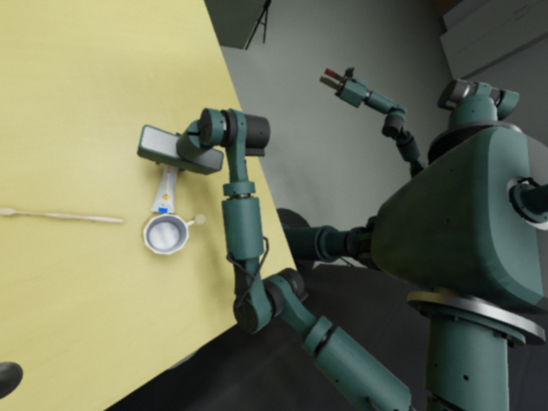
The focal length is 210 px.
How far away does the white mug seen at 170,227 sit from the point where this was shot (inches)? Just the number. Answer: 20.4
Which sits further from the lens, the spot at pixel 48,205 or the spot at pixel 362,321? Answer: spot at pixel 362,321
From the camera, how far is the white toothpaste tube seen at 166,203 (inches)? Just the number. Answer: 20.0
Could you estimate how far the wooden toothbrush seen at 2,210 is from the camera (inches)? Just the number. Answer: 14.9
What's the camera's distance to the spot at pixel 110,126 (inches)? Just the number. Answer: 19.6
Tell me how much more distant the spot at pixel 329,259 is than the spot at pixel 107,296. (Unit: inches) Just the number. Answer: 16.2
